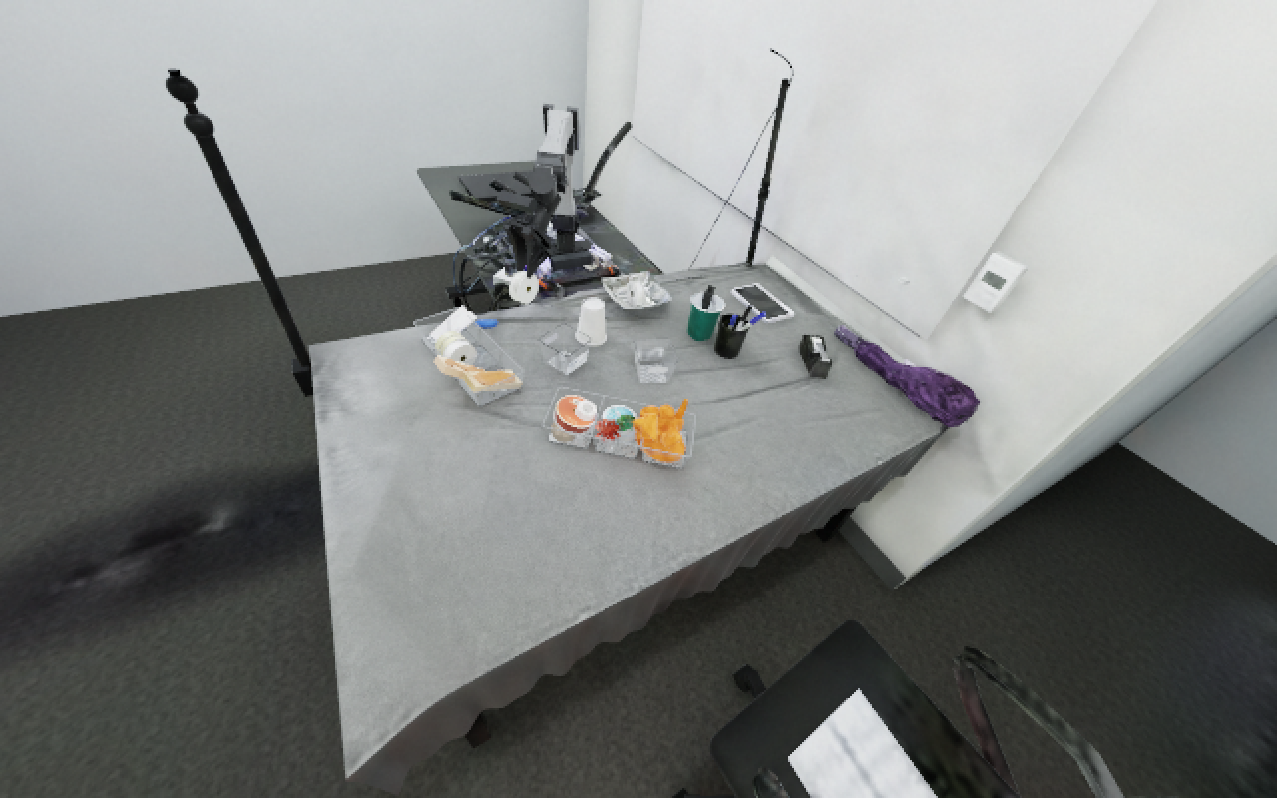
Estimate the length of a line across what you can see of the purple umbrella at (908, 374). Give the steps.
Real size ≈ 44.1 cm
Edges: (838, 328), (971, 416)
Size in the image = √((971 − 838)² + (416 − 328)²) = 159 px
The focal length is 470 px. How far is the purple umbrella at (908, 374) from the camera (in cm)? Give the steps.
Distance = focal length × real size / size in the image = 470 × 44.1 / 159 = 130.4 cm
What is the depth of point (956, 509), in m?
1.405
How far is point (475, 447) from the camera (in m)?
1.029
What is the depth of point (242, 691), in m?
1.266
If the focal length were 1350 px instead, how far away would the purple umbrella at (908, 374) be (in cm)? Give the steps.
Distance = focal length × real size / size in the image = 1350 × 44.1 / 159 = 374.4 cm
